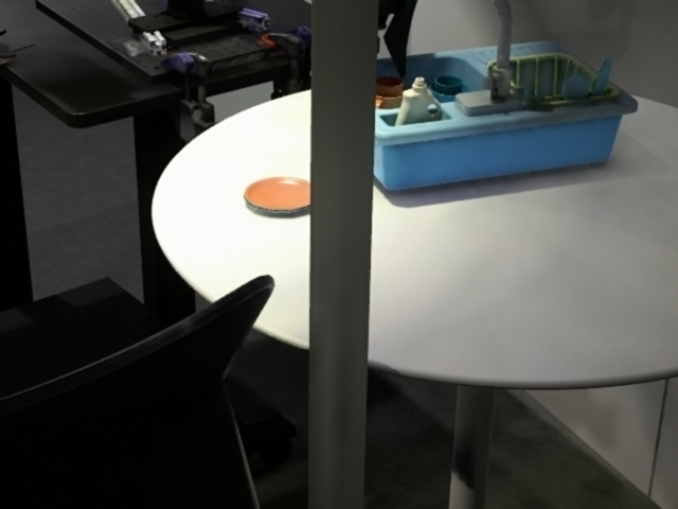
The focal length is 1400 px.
1. Please tell me the depth of the cream bottle at x=416, y=109 as seen from the camera. I need it in feet.
~6.1 feet
2. what is distance of the orange saucer at x=277, y=187 to the camera
I need it in feet.
~6.2 feet
3. quick q: the yellow green dish rack at x=611, y=90 under 9.1 feet from the cam? (Y/N)
Y
4. what depth is the round blue toy utensil at x=582, y=85 at
I need it in feet.
~6.3 feet
